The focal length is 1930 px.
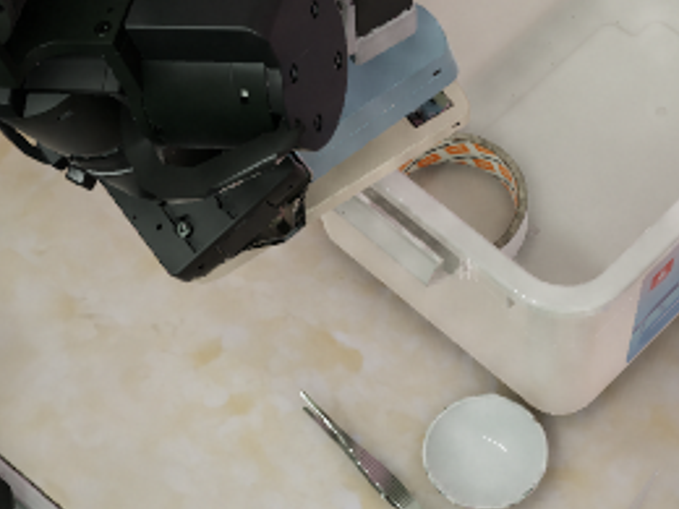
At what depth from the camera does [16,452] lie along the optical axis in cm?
104.0

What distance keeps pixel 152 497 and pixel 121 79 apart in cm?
43.2

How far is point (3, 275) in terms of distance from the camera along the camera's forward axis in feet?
3.60

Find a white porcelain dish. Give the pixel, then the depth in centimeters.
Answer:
[481, 463], 101.3 centimeters

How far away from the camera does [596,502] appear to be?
3.277 feet

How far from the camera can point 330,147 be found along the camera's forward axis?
2.639 ft

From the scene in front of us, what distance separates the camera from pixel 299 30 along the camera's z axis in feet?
2.05

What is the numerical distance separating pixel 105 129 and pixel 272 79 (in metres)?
0.08

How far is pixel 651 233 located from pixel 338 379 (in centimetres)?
23.5

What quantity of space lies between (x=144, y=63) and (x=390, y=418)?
17.22 inches

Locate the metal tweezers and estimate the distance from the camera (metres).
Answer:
(353,452), 1.006 metres

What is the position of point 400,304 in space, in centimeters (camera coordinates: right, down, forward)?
(3.4, 2.7, 106.8)

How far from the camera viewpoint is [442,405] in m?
1.03

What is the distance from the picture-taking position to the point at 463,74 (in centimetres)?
111.8

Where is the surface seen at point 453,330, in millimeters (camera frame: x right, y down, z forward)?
(61, 40, 1028)

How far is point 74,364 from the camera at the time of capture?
1065 mm

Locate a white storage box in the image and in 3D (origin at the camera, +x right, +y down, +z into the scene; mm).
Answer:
(633,14), at (178, -145, 1157)
